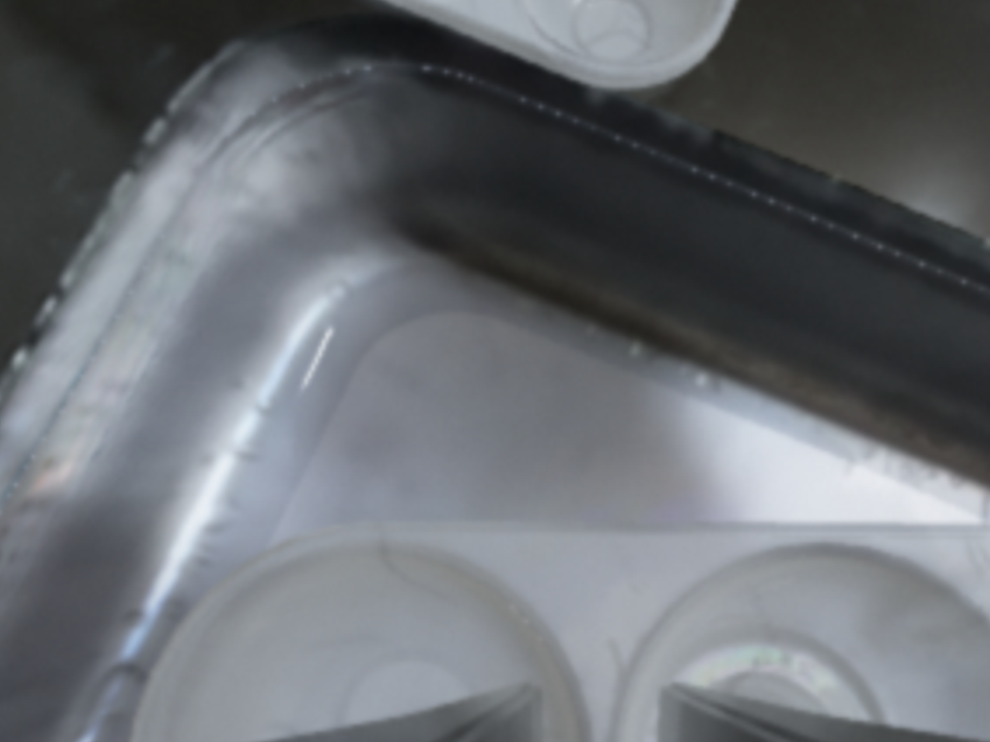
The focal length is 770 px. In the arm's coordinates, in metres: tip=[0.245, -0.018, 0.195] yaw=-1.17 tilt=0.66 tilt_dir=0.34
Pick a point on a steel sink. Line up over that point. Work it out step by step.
Steel sink: at (176, 285)
Spot straight below the gripper: (557, 616)
Error right in the image: about -0.112 m
Error up in the image: about 0.097 m
Image right, in the arm's axes = (cos(yaw), sin(yaw)) = (cos(-1.17), sin(-1.17)) = (0.390, -0.921)
Image up, in the arm's axes = (-sin(yaw), cos(yaw)) = (0.921, 0.390)
Move = error right * image right + error up * image up = -0.112 * (0.390, -0.921) + 0.097 * (0.921, 0.390) = (0.046, 0.141) m
Target = tip + move = (0.245, -0.018) + (0.046, 0.141) = (0.291, 0.123) m
Length of the move = sqrt(0.046^2 + 0.141^2) = 0.148 m
Lined up before the move (within 0.02 m)? 0.148 >= 0.02, so no
